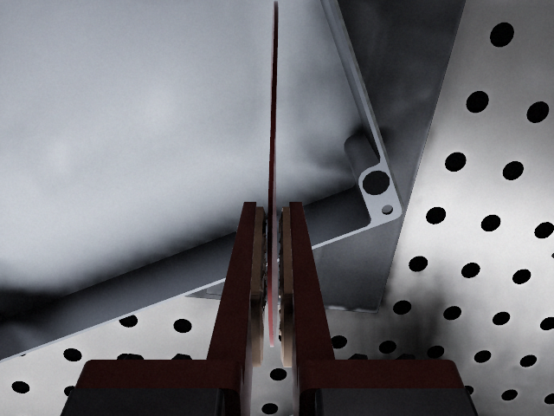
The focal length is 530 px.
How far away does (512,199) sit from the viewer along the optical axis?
1.023ft

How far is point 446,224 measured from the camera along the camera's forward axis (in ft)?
1.043

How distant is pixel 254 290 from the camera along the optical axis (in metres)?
0.114

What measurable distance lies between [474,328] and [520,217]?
8.7 centimetres

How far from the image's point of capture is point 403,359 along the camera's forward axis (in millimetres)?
87

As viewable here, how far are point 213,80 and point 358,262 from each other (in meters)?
0.142

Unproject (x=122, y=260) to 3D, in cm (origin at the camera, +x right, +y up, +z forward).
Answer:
(-8.7, -2.9, 29.7)

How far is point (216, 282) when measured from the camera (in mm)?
258

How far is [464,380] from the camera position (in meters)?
0.383

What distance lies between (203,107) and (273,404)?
23.6 centimetres

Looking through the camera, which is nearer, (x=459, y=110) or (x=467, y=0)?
(x=467, y=0)

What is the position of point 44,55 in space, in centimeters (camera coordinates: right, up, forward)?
(-10.6, 6.9, 24.1)

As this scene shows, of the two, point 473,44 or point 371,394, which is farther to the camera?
point 473,44

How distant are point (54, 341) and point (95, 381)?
212 millimetres

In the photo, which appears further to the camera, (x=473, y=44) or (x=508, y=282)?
(x=508, y=282)

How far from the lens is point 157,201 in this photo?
0.918ft

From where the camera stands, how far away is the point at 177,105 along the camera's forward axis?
25.5 cm
